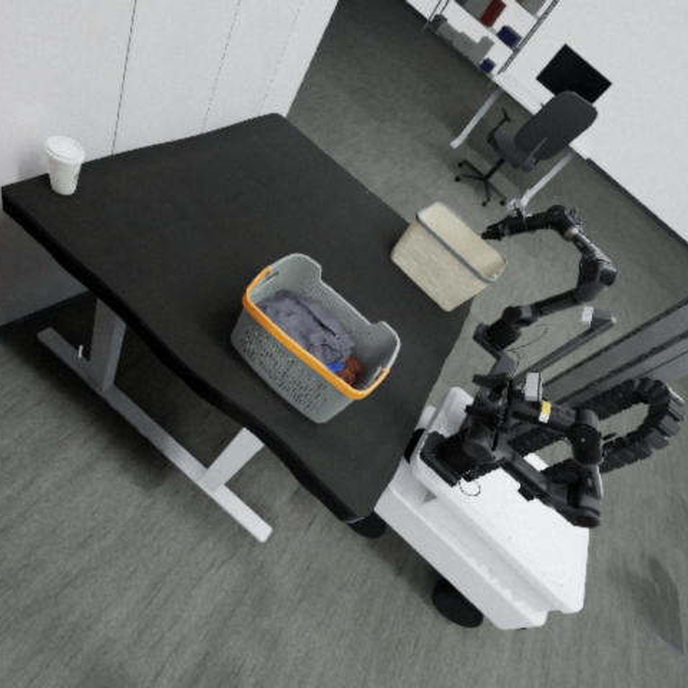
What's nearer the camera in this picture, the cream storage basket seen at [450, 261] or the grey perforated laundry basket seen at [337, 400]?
Should be the grey perforated laundry basket.
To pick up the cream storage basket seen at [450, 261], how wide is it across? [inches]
Something like 13.3 inches.
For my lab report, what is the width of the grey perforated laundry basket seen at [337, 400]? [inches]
Probably around 14.5 inches.
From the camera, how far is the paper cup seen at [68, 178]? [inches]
Depth: 42.0 inches.
